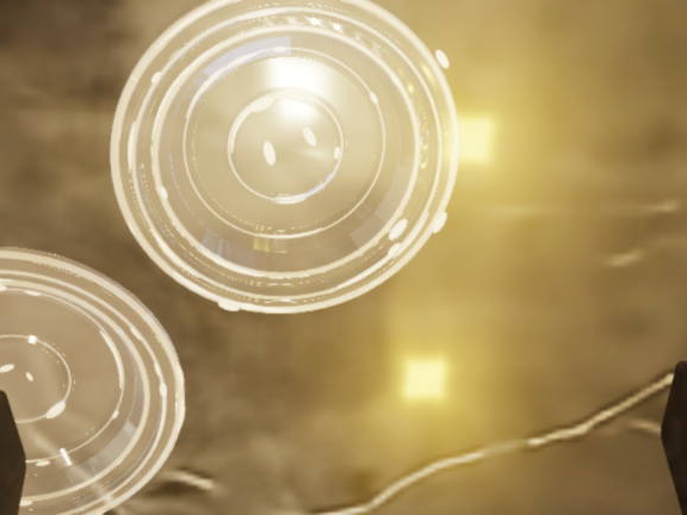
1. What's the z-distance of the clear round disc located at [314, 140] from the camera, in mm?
~216 mm
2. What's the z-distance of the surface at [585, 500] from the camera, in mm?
~298 mm
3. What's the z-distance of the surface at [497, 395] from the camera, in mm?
~270 mm
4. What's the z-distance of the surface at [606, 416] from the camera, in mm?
~281 mm
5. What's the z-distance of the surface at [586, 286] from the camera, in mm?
~255 mm
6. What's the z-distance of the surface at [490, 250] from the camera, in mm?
~244 mm
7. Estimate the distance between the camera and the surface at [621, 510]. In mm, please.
~304 mm
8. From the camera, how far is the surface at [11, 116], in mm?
~204 mm
